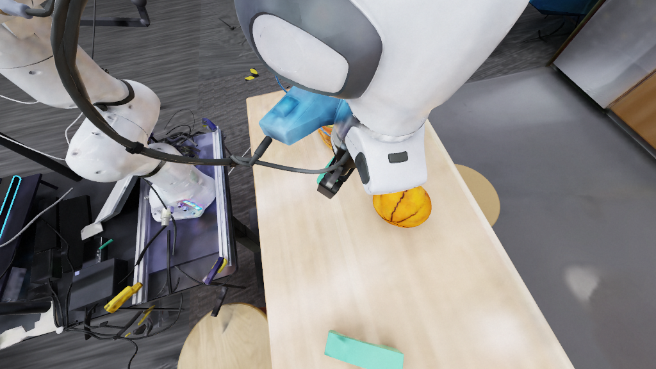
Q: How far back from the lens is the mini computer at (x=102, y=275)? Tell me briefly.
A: Approximately 68.2 cm.
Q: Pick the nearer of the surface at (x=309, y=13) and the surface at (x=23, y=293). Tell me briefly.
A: The surface at (x=309, y=13) is nearer.
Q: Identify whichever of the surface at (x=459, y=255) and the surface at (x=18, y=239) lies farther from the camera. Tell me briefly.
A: The more distant is the surface at (x=18, y=239).
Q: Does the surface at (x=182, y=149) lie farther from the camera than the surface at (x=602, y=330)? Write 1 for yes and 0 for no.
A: 0
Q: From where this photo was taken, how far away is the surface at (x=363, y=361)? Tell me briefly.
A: 43.3 cm, roughly.
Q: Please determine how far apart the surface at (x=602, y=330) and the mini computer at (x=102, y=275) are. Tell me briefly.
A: That's roughly 228.4 cm.
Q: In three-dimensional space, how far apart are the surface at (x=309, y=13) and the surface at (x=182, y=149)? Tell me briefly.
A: I'd say 92.0 cm.
